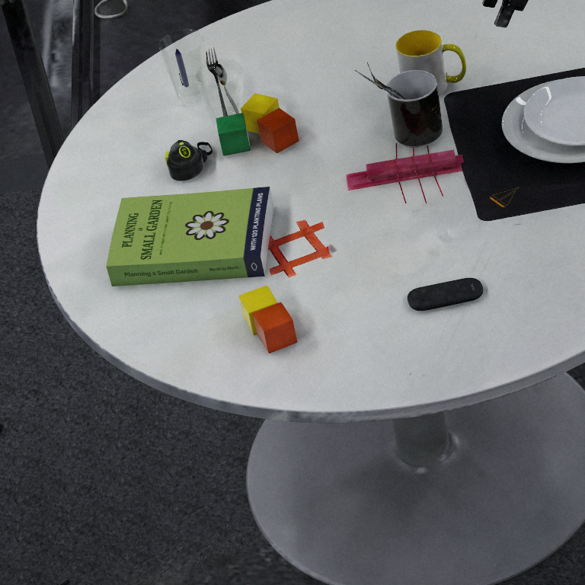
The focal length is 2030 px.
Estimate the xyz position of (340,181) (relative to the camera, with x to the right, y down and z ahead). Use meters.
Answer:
(0.082, -0.189, 3.457)

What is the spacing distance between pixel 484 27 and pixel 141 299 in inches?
35.29

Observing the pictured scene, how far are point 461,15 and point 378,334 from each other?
0.877 metres

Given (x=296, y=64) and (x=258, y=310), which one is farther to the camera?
(x=296, y=64)

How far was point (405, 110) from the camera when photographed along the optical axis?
11.301 ft

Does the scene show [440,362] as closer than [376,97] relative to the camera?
Yes

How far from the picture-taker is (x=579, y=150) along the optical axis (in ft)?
11.147

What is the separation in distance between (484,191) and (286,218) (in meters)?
0.333

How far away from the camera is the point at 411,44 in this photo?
360.8cm

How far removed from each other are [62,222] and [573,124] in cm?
88.9

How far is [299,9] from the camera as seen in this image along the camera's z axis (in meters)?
3.881

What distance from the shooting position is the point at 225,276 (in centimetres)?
330.3

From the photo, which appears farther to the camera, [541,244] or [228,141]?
[228,141]

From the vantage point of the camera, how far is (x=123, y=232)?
3.365 metres

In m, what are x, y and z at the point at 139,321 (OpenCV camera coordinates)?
(-0.247, 0.046, 3.262)

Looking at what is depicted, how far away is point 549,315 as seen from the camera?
3123 mm

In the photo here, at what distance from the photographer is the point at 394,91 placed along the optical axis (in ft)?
11.374
